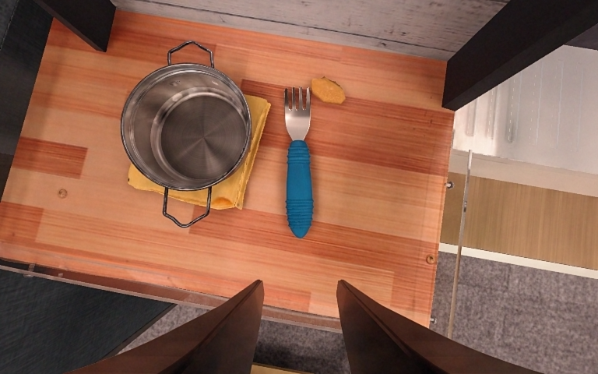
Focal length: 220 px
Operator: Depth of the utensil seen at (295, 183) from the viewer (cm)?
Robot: around 18.5 cm
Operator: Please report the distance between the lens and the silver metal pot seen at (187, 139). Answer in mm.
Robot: around 197 mm
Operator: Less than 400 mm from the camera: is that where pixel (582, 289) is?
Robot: no
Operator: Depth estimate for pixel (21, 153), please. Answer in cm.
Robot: around 20.6 cm
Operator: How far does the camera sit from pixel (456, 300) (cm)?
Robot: around 77.0 cm
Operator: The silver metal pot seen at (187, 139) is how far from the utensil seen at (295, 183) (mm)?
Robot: around 105 mm
